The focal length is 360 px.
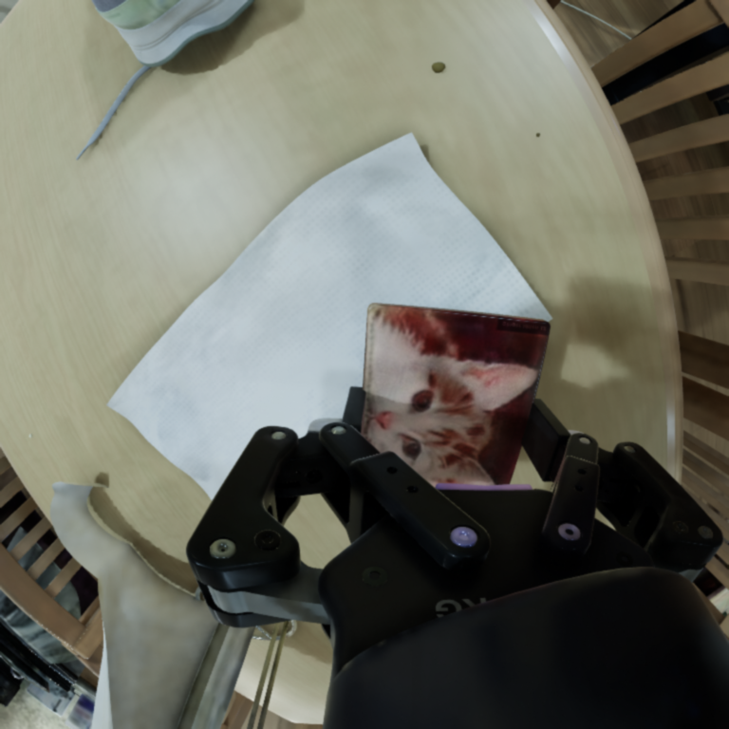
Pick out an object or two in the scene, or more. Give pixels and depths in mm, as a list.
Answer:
- wooden chair [43,609]: 332 mm
- paper towel holder [271,680]: 240 mm
- white paper towel roll [163,658]: 240 mm

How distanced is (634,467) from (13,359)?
0.49m

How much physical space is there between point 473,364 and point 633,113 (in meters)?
0.35

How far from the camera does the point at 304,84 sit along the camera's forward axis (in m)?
0.17

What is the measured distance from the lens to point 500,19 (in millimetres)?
141

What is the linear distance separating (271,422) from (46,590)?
609mm

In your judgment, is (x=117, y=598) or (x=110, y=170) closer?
(x=110, y=170)

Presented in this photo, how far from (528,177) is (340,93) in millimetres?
120

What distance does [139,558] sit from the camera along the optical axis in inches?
12.50

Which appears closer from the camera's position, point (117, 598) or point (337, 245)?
point (337, 245)

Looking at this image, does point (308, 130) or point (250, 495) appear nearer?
point (250, 495)

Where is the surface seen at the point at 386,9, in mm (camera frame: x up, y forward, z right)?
(219, 146, 14)

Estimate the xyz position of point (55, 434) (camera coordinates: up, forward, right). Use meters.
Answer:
(-0.073, 0.279, -0.325)

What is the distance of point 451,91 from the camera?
164 millimetres

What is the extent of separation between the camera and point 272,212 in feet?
0.65

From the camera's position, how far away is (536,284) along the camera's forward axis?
7.76 inches

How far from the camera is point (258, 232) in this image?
20.2cm

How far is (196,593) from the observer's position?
0.33 m
